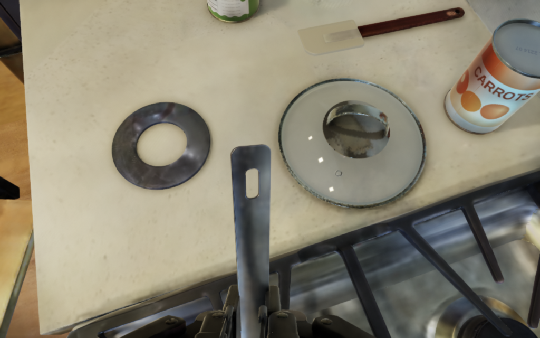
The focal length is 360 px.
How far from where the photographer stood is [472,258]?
41.4 cm

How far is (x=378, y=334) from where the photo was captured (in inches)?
12.37

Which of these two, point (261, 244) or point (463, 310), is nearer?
point (261, 244)

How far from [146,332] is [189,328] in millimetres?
20

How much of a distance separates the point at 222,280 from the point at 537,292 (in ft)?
0.937

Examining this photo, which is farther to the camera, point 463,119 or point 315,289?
point 463,119

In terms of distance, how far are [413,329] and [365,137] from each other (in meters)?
0.210

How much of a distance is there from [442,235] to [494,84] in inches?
6.68

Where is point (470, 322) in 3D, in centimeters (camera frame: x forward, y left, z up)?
(36.9, -20.3, -15.6)

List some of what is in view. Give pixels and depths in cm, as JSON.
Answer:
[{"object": "food can", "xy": [470, 103], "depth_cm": 41.8}, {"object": "brown handled scraper", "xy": [322, 35], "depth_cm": 50.6}, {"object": "metal serving utensil", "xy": [253, 282], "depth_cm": 18.5}, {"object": "glass lid", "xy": [335, 132], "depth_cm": 41.1}]

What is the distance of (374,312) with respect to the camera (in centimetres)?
32.1

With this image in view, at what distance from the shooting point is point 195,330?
0.155 m

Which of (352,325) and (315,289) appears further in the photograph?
(315,289)

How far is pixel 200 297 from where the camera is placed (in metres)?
0.325

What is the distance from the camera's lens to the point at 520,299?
39.6 cm

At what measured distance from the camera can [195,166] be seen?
1.383 ft

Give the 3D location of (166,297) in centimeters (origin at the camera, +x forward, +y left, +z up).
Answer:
(32.8, 9.3, -11.5)

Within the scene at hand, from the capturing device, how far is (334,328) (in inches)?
5.74
